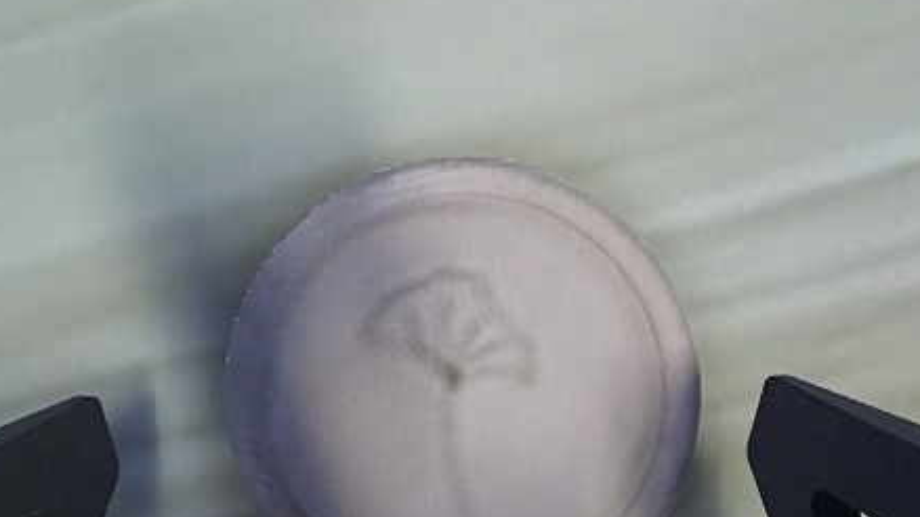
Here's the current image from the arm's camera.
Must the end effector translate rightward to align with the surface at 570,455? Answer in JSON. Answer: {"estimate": true}
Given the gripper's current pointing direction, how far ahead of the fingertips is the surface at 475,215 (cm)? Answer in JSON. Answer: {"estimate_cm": 2.7}
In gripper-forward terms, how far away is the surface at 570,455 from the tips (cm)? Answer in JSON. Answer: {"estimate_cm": 1.0}
